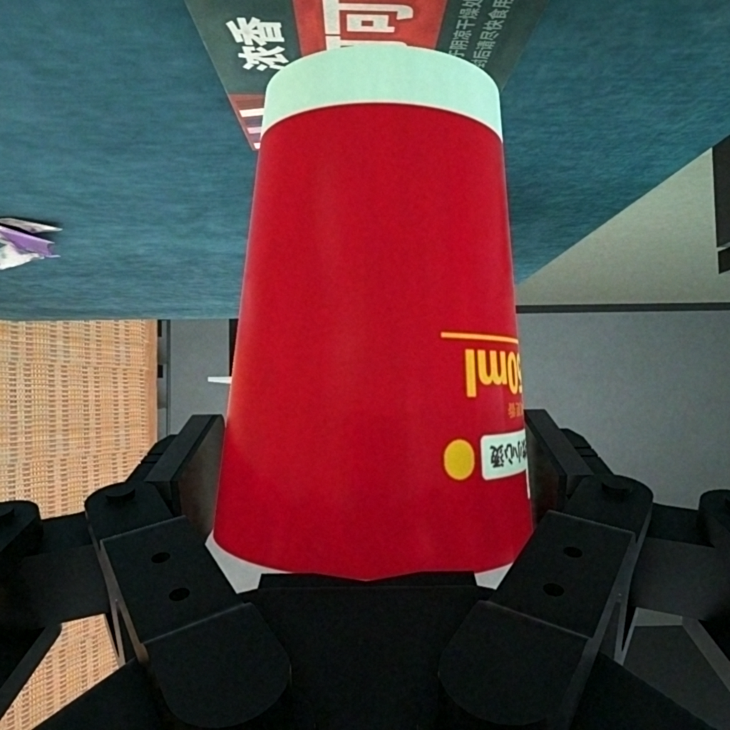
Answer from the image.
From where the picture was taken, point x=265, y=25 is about 0.181 m away.
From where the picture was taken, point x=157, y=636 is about 0.069 m away.
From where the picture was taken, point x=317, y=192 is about 0.118 m away.
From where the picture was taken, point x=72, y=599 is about 0.106 m away.
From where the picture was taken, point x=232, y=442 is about 0.128 m away.
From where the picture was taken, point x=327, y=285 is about 0.115 m away.
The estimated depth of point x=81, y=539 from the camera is 0.106 m.
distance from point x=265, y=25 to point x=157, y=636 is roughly 0.172 m
